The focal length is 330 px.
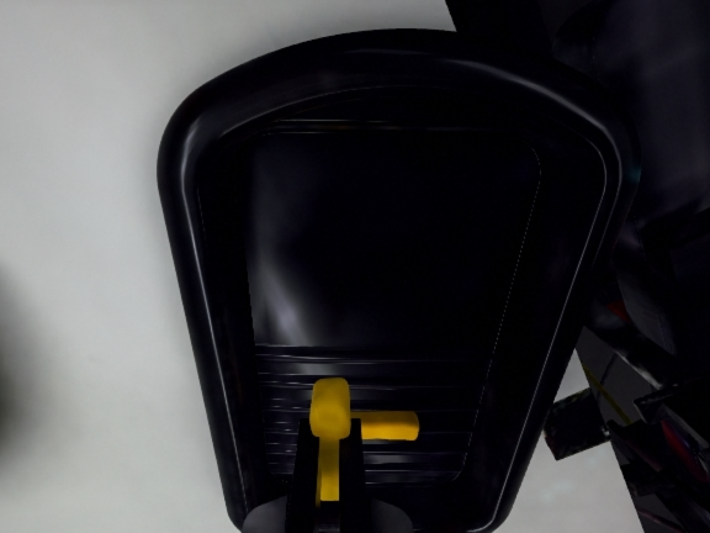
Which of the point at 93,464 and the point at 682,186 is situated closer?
the point at 682,186

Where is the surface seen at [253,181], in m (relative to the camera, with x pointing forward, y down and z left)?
(0.127, -0.033, 0.040)

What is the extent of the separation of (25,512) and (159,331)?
188 millimetres

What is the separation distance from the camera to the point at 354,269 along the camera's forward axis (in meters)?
0.145

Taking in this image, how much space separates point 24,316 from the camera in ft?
0.482

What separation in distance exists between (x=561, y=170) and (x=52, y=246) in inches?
8.08

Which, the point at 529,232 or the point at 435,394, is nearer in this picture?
the point at 529,232

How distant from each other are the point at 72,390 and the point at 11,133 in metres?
0.128

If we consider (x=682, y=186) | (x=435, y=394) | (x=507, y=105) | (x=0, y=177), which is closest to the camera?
(x=507, y=105)

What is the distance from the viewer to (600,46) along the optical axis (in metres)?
0.119

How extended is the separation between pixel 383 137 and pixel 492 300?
0.294ft

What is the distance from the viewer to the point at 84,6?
10.2 centimetres

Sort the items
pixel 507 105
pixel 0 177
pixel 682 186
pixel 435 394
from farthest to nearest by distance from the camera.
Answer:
pixel 435 394 → pixel 682 186 → pixel 0 177 → pixel 507 105

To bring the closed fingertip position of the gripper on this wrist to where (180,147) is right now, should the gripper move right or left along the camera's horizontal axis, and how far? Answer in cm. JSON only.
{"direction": "left", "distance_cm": 4.2}

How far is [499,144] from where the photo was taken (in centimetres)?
12.8

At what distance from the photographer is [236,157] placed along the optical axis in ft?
0.402

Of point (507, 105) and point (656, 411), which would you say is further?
point (656, 411)

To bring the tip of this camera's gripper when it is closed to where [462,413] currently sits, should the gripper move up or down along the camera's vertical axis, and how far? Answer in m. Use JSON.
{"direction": "down", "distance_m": 0.021}

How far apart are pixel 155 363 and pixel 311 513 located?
12.1 cm

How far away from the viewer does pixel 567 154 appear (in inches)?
4.43

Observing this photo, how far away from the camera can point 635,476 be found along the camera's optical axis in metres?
0.291

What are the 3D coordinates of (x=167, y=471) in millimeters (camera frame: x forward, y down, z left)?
(198, 127, 117)

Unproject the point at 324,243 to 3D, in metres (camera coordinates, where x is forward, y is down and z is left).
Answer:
(0.139, -0.010, 0.013)

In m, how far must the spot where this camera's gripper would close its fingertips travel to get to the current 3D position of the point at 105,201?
0.128

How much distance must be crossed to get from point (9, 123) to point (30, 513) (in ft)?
0.830

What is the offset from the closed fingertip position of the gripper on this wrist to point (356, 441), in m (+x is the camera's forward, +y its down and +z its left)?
(-0.013, -0.006, -0.009)

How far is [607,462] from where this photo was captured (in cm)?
21.6
